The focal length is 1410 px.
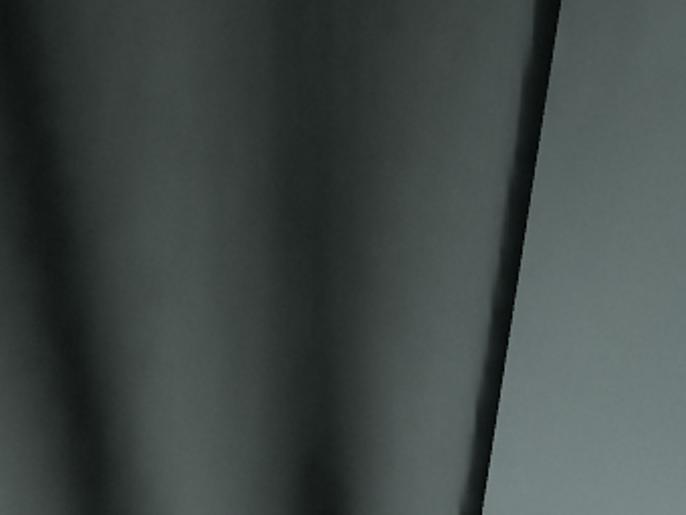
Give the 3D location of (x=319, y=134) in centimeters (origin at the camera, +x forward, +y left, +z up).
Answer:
(8.0, 0.1, 0.7)

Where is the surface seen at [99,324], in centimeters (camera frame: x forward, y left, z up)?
(8.7, 1.5, -0.4)

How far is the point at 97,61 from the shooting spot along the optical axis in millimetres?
82

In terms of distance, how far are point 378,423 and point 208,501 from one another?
1.3 cm

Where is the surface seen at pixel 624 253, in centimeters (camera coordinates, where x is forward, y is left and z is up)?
(7.6, -1.5, 0.0)

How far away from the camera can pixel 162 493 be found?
3.56 inches

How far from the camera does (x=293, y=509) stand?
3.49 inches

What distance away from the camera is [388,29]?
7.7cm

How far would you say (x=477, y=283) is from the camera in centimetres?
8.1

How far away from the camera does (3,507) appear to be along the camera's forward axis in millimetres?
94

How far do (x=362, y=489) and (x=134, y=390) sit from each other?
0.015 m

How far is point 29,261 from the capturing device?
0.087 meters

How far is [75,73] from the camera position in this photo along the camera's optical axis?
0.082 meters

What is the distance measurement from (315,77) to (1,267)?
0.079 feet

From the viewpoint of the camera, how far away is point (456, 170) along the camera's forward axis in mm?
79
